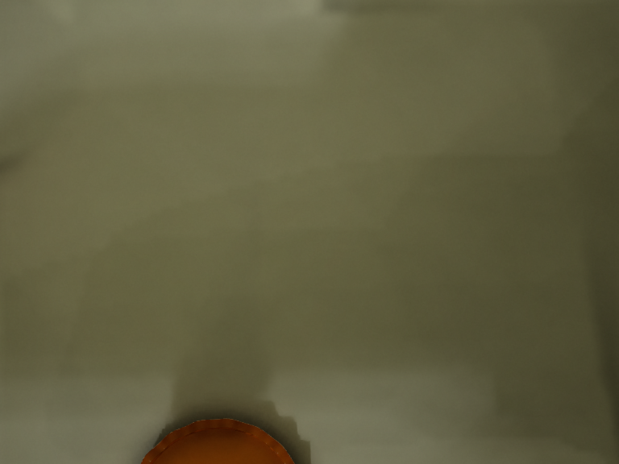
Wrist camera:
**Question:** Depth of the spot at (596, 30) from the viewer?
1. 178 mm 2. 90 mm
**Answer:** 1

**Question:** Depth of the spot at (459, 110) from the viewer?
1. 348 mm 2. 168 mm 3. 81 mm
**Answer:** 2

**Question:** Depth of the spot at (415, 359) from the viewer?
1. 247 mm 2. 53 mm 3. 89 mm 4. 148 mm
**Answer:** 4

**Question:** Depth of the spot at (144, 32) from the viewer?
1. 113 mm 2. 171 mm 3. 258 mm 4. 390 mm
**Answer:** 2

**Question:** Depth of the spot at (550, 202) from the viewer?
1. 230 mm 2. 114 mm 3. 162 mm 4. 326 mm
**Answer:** 3

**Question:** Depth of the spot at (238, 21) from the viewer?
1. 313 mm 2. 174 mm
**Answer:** 2

